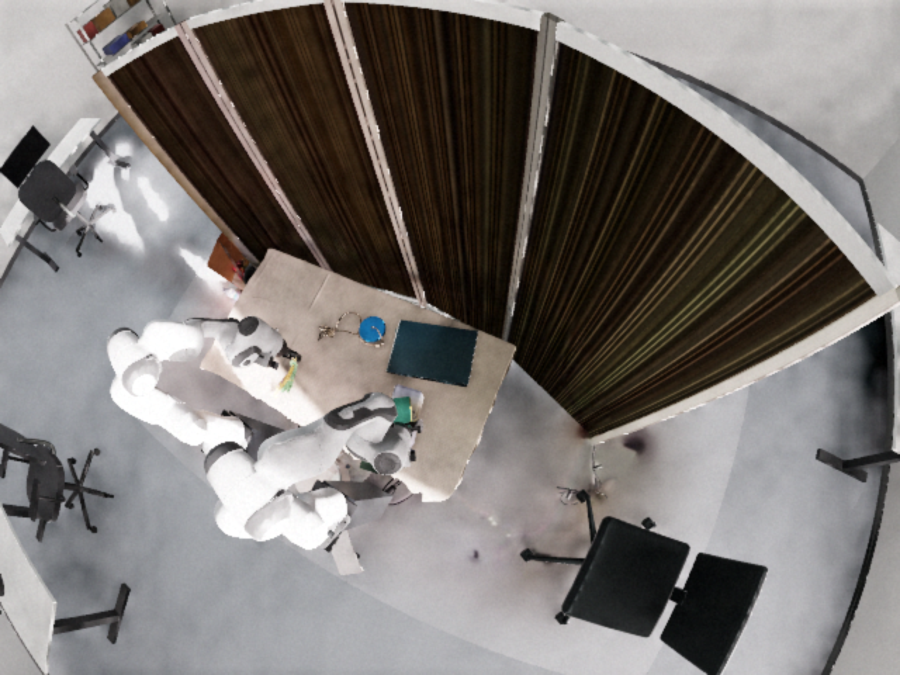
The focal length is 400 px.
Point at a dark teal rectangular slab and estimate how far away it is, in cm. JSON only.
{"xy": [415, 343], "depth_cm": 145.6}
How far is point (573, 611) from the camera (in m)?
1.224
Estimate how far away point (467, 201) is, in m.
1.170
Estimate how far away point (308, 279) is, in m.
1.607
